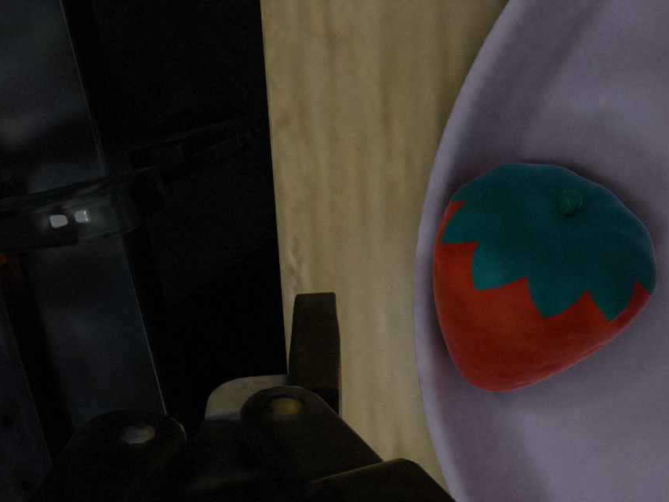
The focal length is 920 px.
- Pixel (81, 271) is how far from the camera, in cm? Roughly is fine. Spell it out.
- thirty-one centimetres
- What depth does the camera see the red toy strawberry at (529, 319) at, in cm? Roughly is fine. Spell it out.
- eighteen centimetres
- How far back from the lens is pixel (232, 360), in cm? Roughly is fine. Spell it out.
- forty-nine centimetres
